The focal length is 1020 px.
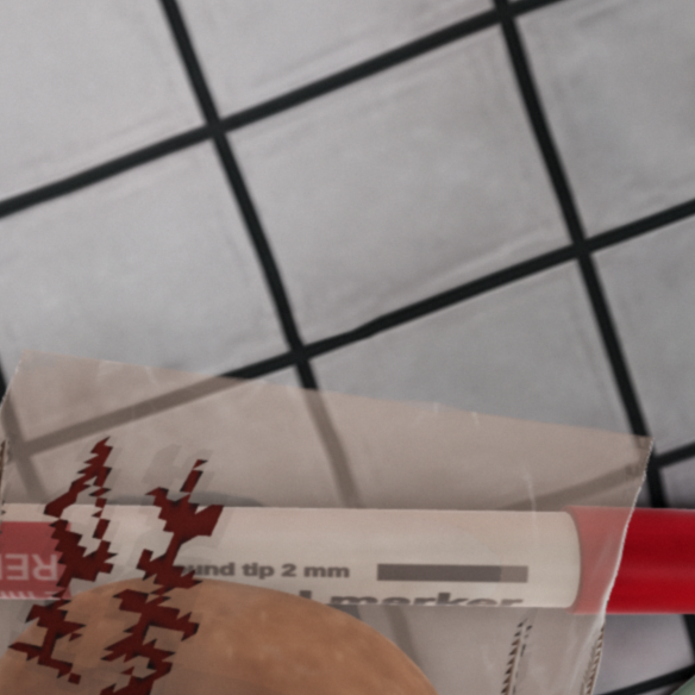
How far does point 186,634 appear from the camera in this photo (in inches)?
4.96

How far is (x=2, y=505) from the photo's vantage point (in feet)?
0.450

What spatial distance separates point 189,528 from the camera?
134 millimetres

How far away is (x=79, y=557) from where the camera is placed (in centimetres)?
13.1

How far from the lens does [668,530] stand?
16.1 cm

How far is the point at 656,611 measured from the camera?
0.162 meters

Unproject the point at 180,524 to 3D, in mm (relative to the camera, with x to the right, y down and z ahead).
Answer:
(-22, 24, 134)

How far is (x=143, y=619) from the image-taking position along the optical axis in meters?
0.127

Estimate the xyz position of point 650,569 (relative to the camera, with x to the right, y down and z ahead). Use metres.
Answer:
(0.046, 0.034, 0.158)

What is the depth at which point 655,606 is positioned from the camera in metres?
0.161

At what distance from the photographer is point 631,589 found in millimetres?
158

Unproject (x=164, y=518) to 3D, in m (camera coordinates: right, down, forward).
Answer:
(-0.024, 0.023, 0.134)
